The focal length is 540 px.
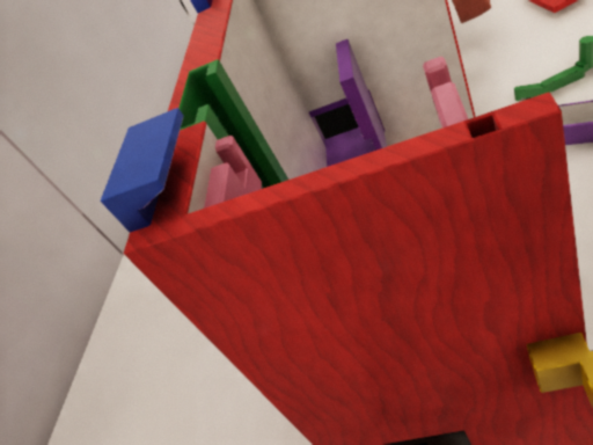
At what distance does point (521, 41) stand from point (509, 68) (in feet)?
0.134

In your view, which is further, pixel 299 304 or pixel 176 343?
pixel 176 343

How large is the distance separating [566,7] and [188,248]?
0.509 m

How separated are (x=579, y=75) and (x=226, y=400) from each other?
0.359m

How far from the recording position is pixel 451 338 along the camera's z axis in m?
0.133

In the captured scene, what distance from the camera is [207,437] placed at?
34.4cm

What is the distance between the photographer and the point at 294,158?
0.207 meters

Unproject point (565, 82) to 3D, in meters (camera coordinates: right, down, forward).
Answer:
(0.210, -0.109, 0.419)

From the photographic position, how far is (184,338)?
41.1 centimetres

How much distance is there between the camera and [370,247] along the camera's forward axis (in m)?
0.109

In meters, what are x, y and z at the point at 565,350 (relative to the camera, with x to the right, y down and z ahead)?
(0.065, 0.031, 0.129)

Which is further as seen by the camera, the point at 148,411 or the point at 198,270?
the point at 148,411

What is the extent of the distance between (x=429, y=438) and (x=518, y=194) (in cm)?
10.5

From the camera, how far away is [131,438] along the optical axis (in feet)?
1.208

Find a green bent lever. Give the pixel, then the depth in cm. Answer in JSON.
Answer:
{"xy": [565, 75], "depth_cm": 41.5}

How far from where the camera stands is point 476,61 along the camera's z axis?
493mm

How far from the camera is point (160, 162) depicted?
0.358ft
